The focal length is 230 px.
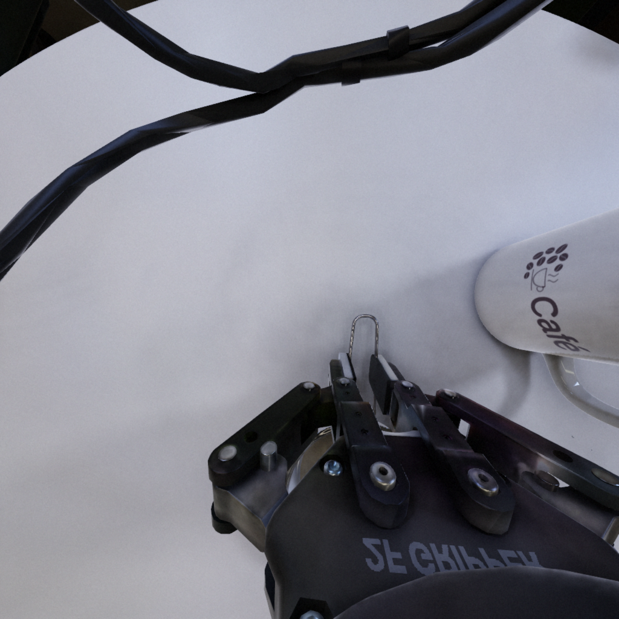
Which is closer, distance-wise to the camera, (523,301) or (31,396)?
(523,301)

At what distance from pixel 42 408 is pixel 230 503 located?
0.207m

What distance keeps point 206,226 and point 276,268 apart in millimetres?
63

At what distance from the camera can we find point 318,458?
0.174 meters

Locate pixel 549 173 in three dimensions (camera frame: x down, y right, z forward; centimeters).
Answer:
(-10.5, 18.5, 18.0)

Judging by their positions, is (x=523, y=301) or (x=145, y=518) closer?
(x=523, y=301)

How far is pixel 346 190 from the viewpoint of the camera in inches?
7.06

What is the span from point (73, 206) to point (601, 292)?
324 mm

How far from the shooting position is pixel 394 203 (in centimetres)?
17.9

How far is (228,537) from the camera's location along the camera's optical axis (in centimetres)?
17.3

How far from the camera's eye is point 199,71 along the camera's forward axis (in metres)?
0.064

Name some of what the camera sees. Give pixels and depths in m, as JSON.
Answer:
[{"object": "white mug", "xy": [541, 280], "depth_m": 0.125}]

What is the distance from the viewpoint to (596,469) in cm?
7.3

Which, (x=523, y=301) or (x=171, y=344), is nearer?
(x=523, y=301)

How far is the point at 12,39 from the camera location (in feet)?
1.519

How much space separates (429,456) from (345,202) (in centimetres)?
16.6

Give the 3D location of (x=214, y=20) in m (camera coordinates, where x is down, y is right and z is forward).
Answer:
(-0.227, -0.075, 0.182)

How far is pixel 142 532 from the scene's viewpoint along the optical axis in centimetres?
17.3
